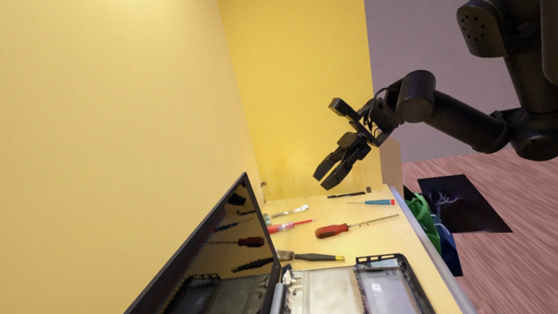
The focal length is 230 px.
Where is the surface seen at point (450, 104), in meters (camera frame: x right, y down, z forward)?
(0.382, -0.116, 0.514)

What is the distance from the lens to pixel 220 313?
26.7 centimetres

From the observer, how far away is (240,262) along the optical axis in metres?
0.34

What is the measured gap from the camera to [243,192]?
0.40 meters

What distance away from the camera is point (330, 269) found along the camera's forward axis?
0.47 meters

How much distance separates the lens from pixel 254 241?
399 millimetres

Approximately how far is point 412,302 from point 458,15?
1.681ft

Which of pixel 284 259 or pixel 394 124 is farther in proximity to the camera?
pixel 394 124

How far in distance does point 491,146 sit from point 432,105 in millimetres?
169

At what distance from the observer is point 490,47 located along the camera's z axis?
16.04 inches

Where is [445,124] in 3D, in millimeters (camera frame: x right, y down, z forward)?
(382, -76, 529)

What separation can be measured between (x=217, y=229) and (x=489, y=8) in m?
0.54

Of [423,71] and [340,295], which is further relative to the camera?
[423,71]

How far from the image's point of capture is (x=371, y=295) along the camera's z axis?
397 millimetres

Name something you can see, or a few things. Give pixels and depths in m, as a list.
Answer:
- red screwdriver (284, 225): 0.651 m

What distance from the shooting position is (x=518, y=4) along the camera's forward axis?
1.137 ft

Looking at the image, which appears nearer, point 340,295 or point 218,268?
point 218,268

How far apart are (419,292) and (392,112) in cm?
39.8
